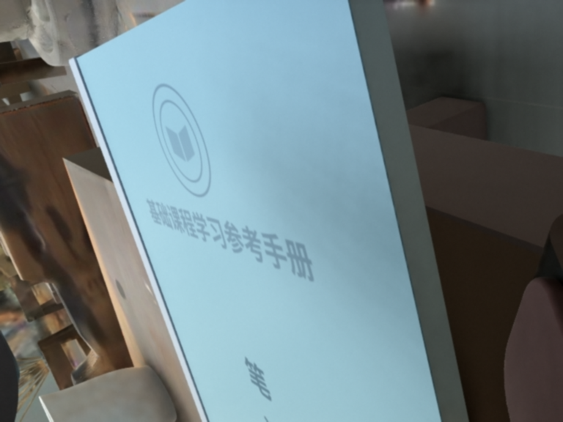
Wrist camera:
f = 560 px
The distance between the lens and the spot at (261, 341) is 20.7 centimetres.
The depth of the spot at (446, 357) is 12.9 centimetres.
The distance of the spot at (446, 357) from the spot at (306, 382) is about 6.9 centimetres.
